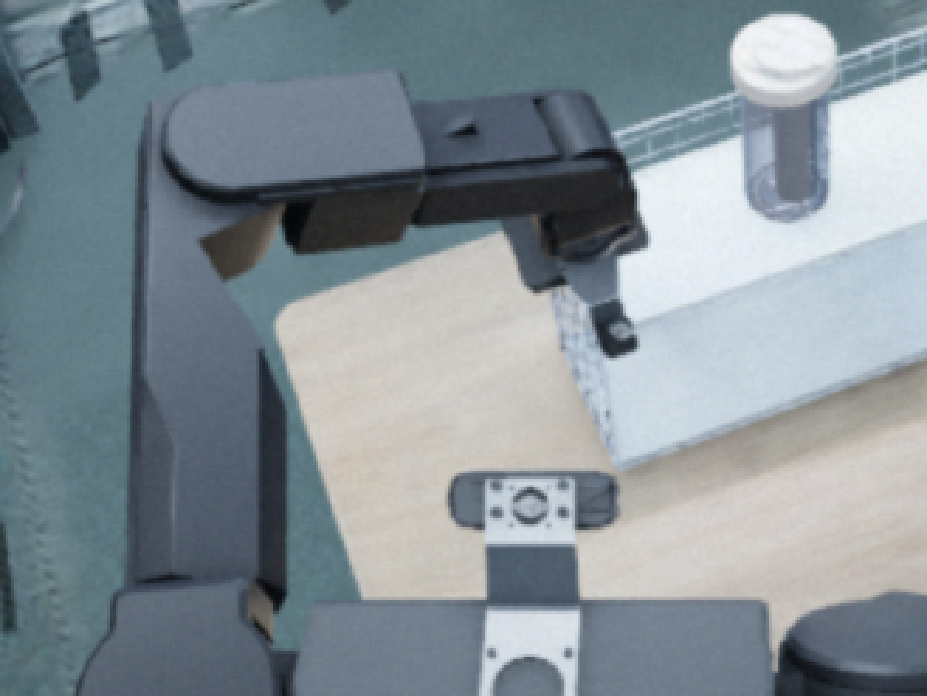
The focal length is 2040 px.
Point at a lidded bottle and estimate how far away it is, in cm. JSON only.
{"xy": [798, 80], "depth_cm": 155.9}
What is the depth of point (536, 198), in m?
1.403
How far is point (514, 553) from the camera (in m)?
1.132
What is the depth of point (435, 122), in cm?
138.1
